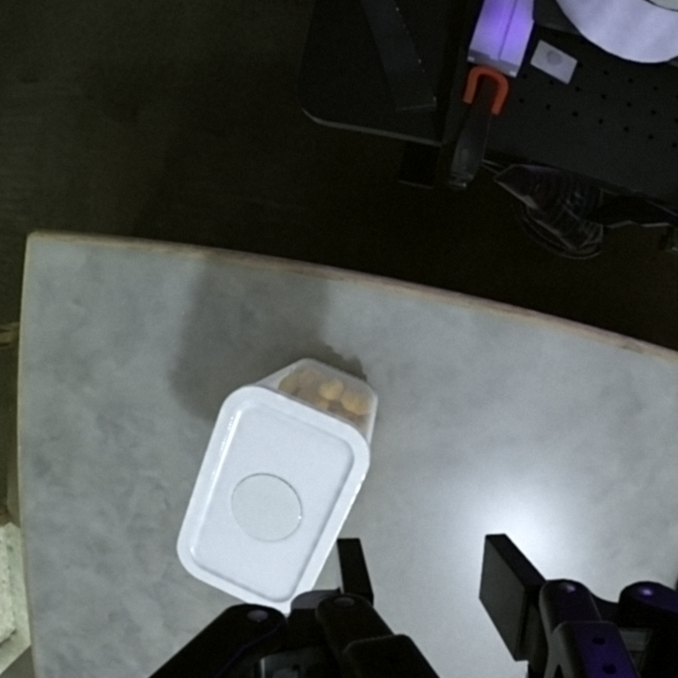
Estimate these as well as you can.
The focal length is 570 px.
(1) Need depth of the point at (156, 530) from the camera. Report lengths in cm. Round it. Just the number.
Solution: 57
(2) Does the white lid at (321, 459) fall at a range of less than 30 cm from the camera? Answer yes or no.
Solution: No.
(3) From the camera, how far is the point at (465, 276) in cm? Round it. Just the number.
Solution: 123
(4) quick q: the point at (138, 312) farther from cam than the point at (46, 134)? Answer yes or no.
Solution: No.
